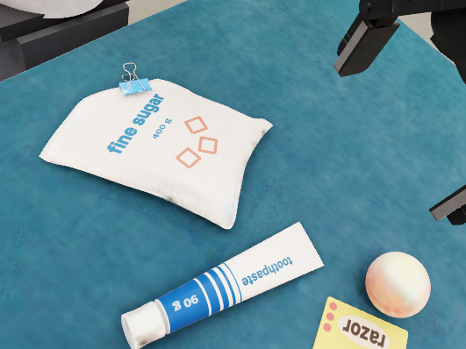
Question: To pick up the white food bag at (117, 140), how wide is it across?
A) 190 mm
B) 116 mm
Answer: A

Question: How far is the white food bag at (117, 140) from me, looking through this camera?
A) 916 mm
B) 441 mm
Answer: B

